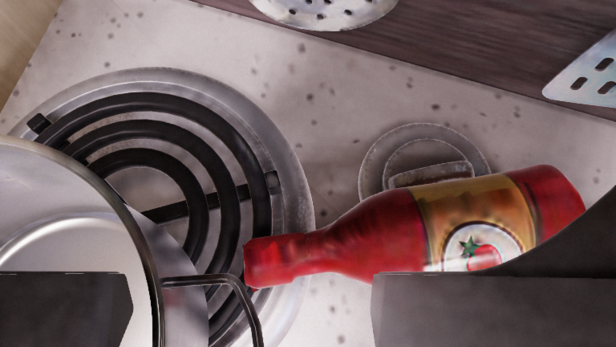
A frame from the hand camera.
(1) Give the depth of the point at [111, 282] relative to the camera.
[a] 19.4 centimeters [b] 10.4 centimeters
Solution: b
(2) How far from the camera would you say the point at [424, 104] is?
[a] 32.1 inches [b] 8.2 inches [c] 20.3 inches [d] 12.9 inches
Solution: b
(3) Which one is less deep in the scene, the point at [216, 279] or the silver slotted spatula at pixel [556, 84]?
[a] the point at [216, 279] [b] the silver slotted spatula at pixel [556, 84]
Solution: a
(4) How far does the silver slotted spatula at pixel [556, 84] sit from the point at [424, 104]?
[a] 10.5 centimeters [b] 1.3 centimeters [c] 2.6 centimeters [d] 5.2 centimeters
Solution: d
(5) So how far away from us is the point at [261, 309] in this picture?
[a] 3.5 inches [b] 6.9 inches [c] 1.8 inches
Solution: b
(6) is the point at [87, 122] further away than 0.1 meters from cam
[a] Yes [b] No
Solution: a
